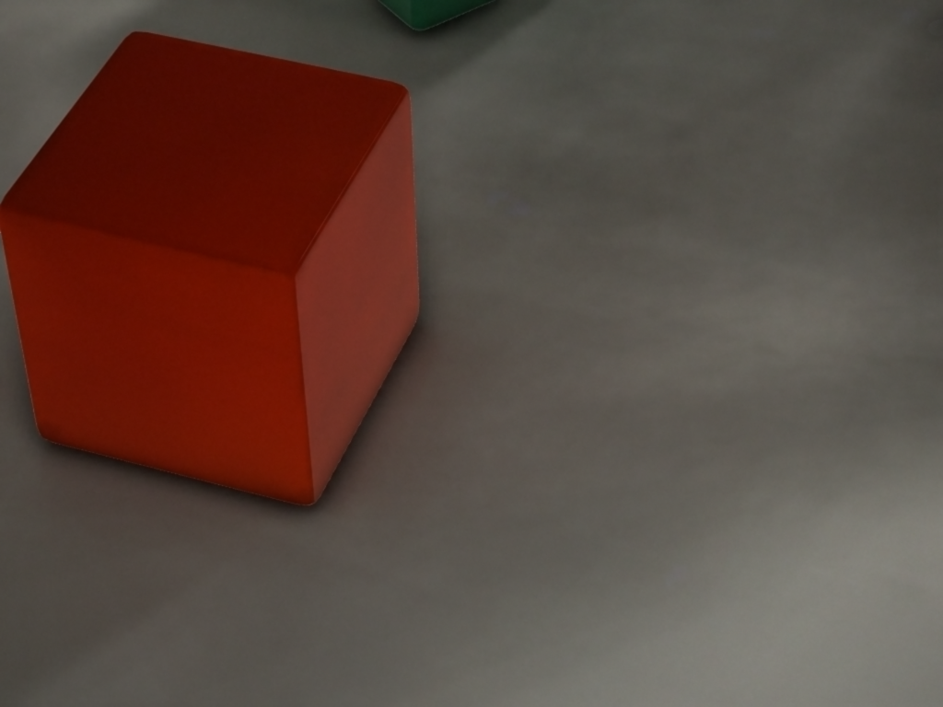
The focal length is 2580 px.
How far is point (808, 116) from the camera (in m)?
0.482
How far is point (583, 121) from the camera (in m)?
0.482
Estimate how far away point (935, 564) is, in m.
0.400
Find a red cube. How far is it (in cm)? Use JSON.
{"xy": [215, 201], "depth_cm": 38.9}
